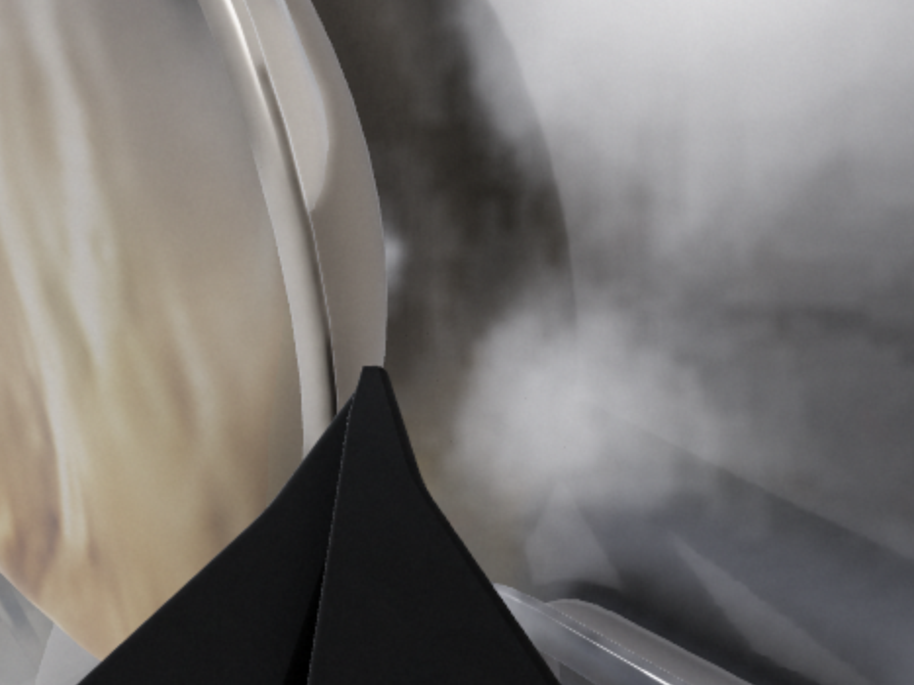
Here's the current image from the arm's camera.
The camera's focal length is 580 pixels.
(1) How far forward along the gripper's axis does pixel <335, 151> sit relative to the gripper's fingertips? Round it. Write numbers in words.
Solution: Three centimetres
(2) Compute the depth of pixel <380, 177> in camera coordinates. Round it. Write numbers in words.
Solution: Twelve centimetres
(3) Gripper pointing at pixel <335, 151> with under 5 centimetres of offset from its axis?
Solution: Yep
